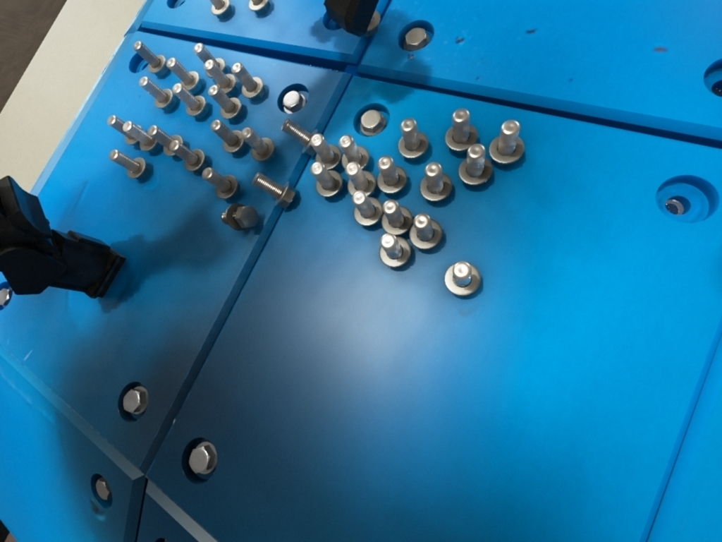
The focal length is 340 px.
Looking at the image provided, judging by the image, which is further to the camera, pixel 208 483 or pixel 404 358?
pixel 208 483

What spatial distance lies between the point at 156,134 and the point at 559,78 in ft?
1.59

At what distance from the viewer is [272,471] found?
34.6 centimetres

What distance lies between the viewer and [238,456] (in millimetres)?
360

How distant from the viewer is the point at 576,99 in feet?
1.14

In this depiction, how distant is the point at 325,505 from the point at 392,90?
1.491 ft

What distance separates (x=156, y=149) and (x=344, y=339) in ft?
1.32

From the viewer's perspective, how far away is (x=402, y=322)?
0.34m

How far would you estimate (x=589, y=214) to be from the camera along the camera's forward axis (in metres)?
0.32

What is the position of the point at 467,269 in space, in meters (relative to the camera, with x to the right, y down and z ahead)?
(0.091, -0.001, 0.292)

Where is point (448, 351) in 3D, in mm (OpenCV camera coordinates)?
(83, 77, 326)

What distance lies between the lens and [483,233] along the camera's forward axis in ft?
1.13

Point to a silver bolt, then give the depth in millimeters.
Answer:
(464, 115), 327 millimeters

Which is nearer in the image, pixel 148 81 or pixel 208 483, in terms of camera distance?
pixel 208 483

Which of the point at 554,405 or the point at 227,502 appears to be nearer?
the point at 554,405

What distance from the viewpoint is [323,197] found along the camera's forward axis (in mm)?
406

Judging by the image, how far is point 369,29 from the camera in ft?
1.41

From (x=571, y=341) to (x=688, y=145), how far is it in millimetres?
208
